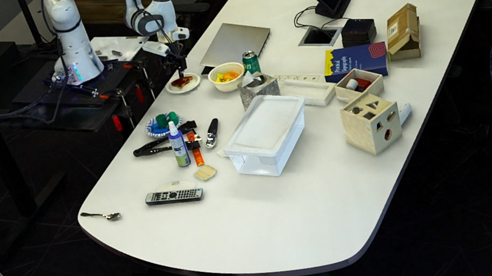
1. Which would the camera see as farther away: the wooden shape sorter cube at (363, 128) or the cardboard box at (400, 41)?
the cardboard box
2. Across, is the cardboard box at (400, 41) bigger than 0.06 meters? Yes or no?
yes
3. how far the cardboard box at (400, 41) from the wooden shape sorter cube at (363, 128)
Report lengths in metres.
0.57 meters
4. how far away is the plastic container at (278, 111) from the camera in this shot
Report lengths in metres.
2.95 meters
